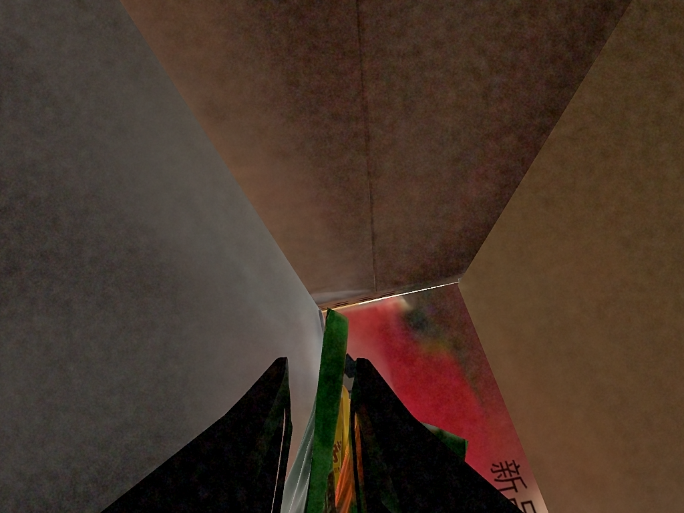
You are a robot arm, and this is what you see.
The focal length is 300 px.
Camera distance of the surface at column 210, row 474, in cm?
4.6
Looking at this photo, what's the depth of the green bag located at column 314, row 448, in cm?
7.5
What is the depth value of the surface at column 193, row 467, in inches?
1.8
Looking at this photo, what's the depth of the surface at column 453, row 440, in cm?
8.5
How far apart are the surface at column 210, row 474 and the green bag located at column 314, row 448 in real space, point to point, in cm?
3.6
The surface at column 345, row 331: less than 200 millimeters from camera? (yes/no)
Yes
